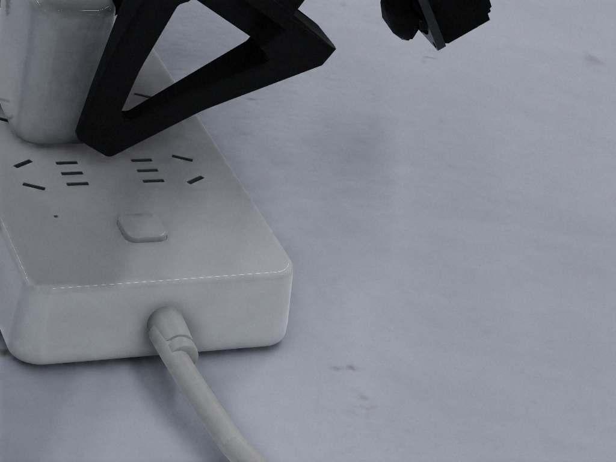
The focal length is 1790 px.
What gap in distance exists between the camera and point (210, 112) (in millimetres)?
673

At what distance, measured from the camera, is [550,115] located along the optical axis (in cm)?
72.6

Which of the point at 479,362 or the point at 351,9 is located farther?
the point at 351,9

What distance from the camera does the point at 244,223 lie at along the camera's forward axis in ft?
1.829

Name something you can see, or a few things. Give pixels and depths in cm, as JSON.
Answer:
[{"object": "white power strip cord", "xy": [195, 394], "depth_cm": 50.2}]

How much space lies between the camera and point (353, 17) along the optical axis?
0.771 m

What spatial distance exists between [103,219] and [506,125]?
222 millimetres

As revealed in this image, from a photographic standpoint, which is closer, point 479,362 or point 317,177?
point 479,362

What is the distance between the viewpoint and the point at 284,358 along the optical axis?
548mm

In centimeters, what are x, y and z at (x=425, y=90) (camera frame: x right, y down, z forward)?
(4.7, -5.7, 72.4)

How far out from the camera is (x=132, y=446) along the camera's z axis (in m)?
0.499

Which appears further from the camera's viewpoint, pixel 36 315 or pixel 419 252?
pixel 419 252

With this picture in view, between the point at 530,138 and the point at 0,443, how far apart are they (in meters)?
0.292

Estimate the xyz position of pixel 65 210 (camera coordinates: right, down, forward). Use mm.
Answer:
(-74, -6, 544)

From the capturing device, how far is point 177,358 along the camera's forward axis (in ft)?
1.676

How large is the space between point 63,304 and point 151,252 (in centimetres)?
3.5

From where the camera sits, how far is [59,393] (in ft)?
1.683

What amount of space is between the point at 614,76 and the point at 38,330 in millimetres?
345
